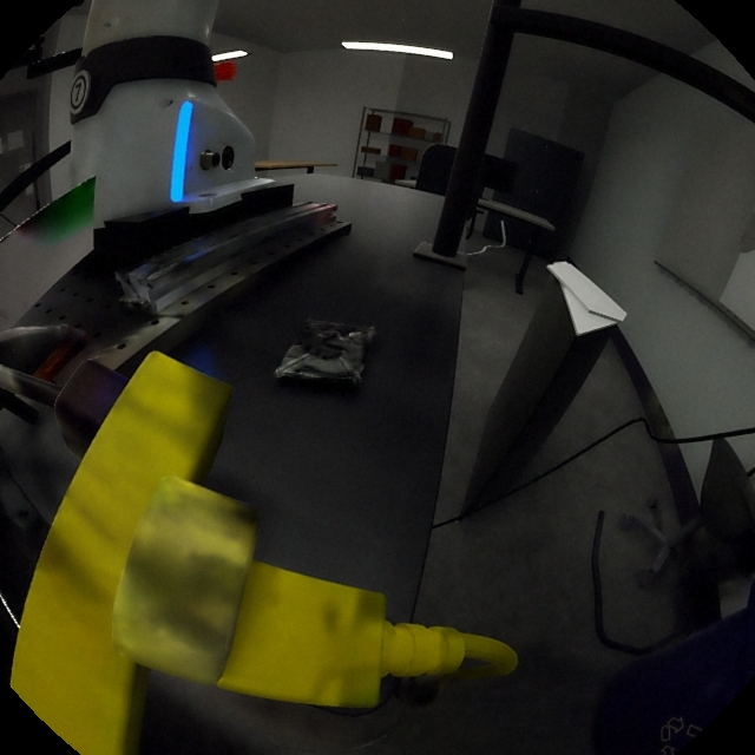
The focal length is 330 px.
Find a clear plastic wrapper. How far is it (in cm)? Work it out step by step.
Location: (315, 354)
Opposite edges: (290, 347), (366, 358)
Span in pixels = √((366 − 290)² + (358 − 347)²) = 77 px
Real span ≈ 3.9 cm
Depth = focal length × real span ÷ span in pixels = 330 × 3.9 ÷ 77 = 16.7 cm
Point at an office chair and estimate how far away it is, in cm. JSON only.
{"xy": [724, 518], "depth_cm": 51.7}
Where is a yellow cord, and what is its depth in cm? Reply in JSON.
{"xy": [496, 648], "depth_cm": 8.4}
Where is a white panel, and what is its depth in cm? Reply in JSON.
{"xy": [575, 280], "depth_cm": 86.1}
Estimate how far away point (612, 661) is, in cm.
58.8
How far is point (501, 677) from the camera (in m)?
0.597
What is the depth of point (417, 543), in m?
0.099
